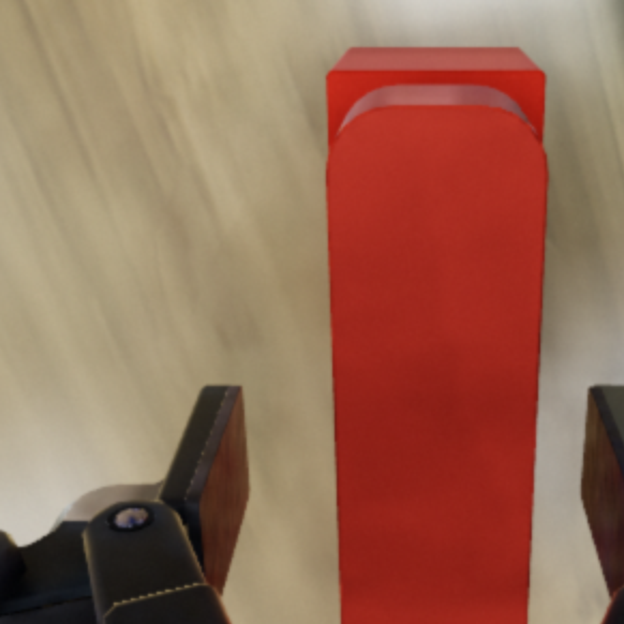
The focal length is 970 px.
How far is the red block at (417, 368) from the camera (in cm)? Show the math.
Real span: about 2.8 cm
Edges: (332, 368), (539, 368)
Span in the image = 539 - 332 = 207 px
Depth = focal length * real span / span in the image = 970 * 2.8 / 207 = 13.1 cm
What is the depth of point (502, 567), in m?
0.141
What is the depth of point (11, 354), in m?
0.195
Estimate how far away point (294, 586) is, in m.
0.213
